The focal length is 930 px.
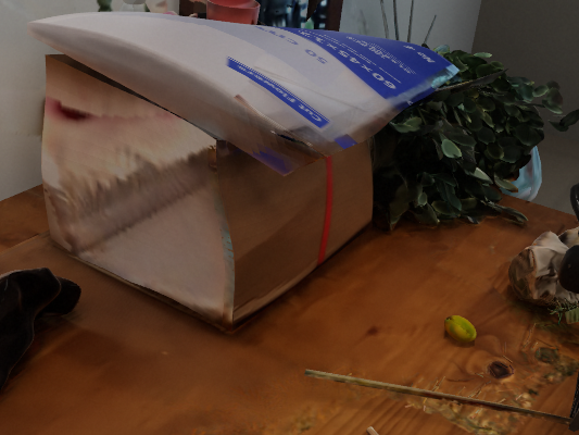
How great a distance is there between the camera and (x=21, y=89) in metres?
1.70

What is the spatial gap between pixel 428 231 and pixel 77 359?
441 mm

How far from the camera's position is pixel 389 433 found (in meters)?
0.70

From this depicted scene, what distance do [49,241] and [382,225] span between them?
0.36 metres

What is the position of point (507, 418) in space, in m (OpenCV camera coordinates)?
(0.172, 0.158, 0.738)

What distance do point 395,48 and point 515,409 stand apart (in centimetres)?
49.9

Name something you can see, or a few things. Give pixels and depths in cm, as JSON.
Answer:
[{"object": "thin stick", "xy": [378, 385], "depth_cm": 72.3}, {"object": "crumpled black cloth", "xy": [4, 333], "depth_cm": 70.5}]

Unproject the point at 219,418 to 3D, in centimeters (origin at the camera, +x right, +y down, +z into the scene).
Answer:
(-5.2, 15.0, 69.8)

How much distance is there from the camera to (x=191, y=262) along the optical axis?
795mm

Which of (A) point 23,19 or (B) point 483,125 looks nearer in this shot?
(B) point 483,125

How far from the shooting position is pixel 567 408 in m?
0.76

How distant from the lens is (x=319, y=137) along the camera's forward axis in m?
0.67

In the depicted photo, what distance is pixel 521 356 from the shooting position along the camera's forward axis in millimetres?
821

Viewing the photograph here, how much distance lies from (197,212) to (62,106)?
169 millimetres

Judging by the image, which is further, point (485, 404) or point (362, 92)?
point (362, 92)

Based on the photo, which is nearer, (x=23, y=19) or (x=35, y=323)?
(x=35, y=323)

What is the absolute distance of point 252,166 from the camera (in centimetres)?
76.4

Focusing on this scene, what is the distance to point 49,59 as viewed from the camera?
32.29 inches
